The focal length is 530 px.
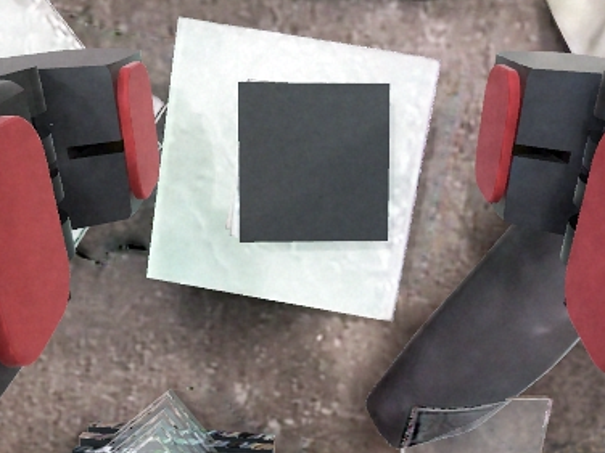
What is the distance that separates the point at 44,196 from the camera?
86 mm

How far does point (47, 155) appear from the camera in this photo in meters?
0.110

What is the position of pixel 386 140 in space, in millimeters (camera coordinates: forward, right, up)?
(161, 26, 26)

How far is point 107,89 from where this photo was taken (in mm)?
125

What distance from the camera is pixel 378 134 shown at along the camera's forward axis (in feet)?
0.529

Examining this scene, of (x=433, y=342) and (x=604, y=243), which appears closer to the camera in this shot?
(x=604, y=243)

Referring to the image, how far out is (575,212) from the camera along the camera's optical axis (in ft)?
0.408

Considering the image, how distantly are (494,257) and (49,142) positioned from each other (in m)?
0.178

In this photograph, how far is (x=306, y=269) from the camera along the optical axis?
18.4 centimetres

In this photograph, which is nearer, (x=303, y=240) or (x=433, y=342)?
(x=303, y=240)

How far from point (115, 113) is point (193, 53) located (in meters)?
0.065

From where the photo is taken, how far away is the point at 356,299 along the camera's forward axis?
182mm

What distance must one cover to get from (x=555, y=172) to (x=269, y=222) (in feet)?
0.265

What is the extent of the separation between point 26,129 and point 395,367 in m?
0.190

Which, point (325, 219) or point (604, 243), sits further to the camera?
point (325, 219)

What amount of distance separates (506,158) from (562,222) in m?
0.021

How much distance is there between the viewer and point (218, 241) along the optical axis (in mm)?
187

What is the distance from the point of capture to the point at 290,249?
0.604 ft

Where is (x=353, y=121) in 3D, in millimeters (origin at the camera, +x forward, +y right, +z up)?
(161, 15, 32)

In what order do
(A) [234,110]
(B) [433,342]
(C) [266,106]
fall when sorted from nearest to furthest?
(C) [266,106] → (A) [234,110] → (B) [433,342]

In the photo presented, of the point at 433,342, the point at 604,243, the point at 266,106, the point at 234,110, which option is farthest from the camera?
the point at 433,342

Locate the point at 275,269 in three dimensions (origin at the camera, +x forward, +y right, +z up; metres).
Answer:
(0.185, -0.009, -0.015)

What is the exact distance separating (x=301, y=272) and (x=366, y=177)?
0.043m
